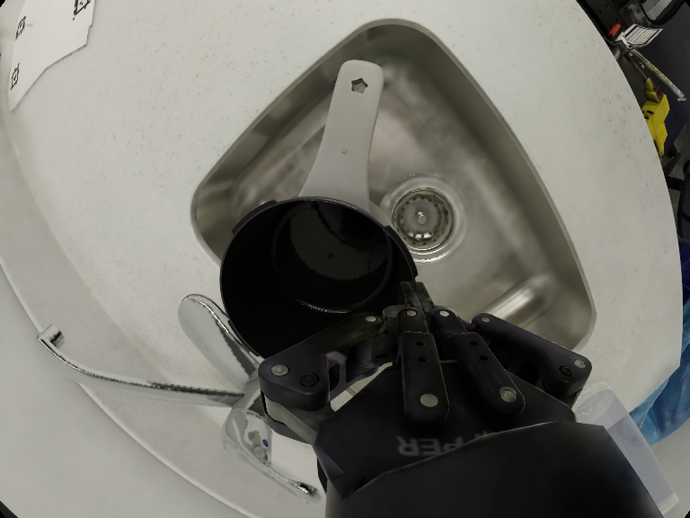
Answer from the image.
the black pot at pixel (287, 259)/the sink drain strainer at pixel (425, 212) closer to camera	black pot
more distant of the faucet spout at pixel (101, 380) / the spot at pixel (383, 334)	faucet spout at pixel (101, 380)
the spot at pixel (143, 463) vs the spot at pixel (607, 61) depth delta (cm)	8.5
